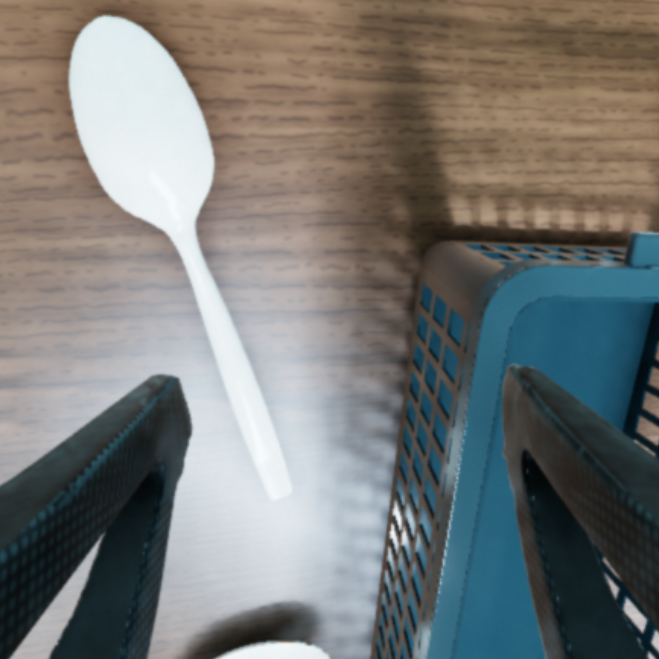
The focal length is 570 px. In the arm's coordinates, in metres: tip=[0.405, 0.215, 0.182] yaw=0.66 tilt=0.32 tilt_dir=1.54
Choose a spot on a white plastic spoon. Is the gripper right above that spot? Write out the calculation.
White plastic spoon: at (137, 146)
Where the gripper would land: (288, 255)
Error right in the picture ≈ -0.043 m
Error up in the picture ≈ 0.038 m
Picture right, in the arm's axes = (cos(yaw), sin(yaw)) = (cos(0.66), sin(0.66)) = (0.790, 0.613)
Picture up, in the arm's axes = (-sin(yaw), cos(yaw)) = (-0.613, 0.790)
Move = error right × picture right + error up × picture up = -0.043 × (0.790, 0.613) + 0.038 × (-0.613, 0.790) = (-0.057, 0.004) m
Target = tip + move = (0.405, 0.215) + (-0.057, 0.004) = (0.348, 0.219) m
Distance to move = √((-0.057)² + 0.004²) = 0.057 m
Lined up (within 0.02 m)? 0.057 ≥ 0.02, so no
